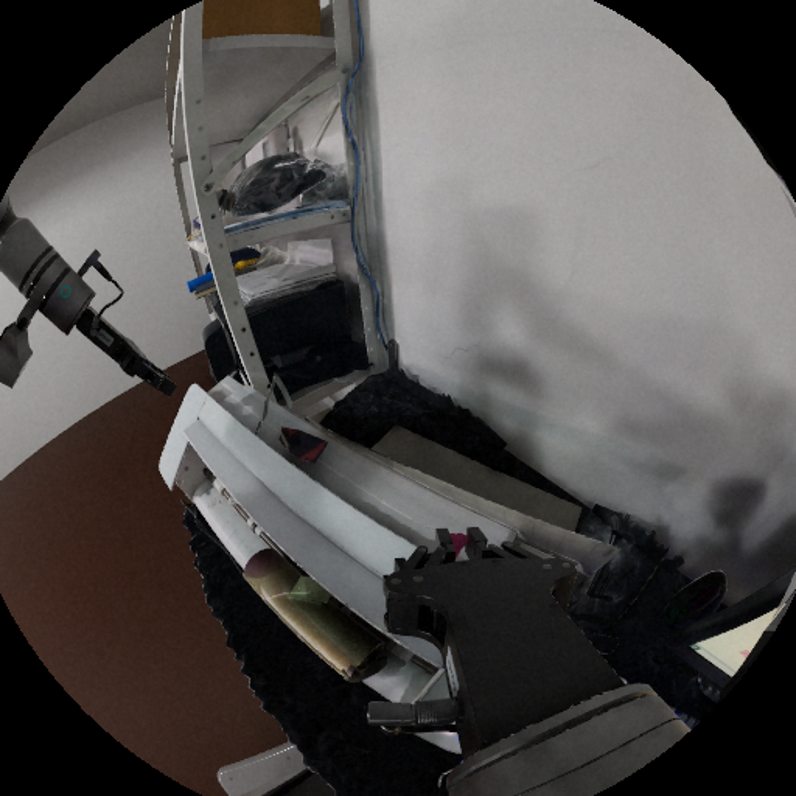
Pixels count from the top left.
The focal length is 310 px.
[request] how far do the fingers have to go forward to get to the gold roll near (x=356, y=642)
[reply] 0.026m
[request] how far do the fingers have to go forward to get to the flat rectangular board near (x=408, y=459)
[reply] 0.313m
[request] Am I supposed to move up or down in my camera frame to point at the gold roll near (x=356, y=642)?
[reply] down
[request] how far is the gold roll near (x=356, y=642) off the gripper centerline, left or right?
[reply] left 0.072m
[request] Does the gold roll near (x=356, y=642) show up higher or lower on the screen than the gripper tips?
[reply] lower
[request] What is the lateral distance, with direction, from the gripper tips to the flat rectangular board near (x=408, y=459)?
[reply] left 0.016m
